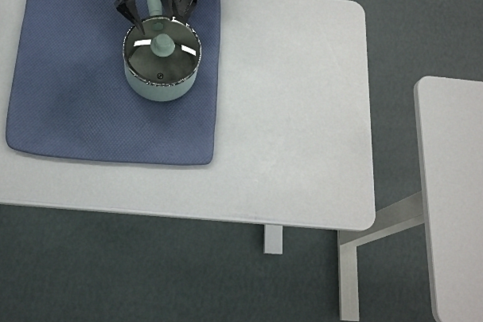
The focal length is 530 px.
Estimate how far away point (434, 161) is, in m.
1.25
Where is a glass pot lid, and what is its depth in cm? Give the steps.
Pixel: (165, 37)
Edges: (122, 50), (201, 50)
Size in pixels = 201 - 122 = 79 px
Physical size ≈ 16.8 cm
Depth = focal length × physical size / size in pixels = 530 × 16.8 / 79 = 112.7 cm
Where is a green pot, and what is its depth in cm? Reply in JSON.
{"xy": [138, 86], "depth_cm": 115.6}
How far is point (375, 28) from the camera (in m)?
2.26
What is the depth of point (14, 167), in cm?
112.4
